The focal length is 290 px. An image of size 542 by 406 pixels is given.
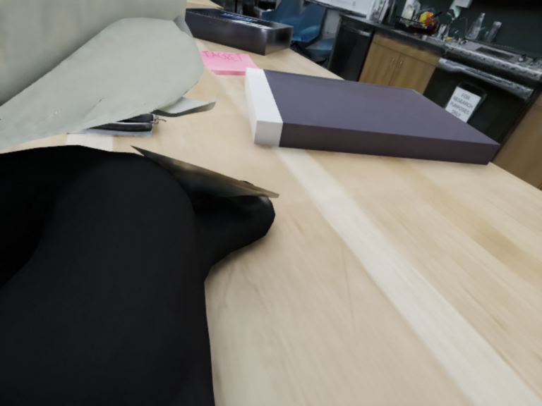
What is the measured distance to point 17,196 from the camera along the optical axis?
0.280ft

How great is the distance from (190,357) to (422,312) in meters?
0.099

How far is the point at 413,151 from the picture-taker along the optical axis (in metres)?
0.242

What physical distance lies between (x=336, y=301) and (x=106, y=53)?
0.121m

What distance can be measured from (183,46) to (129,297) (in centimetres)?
8.9

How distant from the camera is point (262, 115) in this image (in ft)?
0.717

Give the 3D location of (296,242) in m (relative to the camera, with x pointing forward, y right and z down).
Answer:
(0.146, 0.013, 0.020)

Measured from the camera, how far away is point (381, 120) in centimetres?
25.0

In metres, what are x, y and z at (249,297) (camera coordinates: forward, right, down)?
(0.117, -0.009, 0.038)

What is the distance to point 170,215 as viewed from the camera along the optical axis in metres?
0.086

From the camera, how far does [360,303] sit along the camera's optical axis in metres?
0.123

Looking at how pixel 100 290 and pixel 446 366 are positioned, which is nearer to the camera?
pixel 100 290

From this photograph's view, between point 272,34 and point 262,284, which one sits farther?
point 272,34

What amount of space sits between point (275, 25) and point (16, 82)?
54.0 centimetres

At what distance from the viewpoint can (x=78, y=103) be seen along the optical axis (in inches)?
3.28

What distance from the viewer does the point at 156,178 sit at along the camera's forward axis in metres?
0.094

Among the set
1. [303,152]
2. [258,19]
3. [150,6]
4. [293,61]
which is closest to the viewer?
[150,6]

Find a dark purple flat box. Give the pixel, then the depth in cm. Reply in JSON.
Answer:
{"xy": [283, 120], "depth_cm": 21.7}
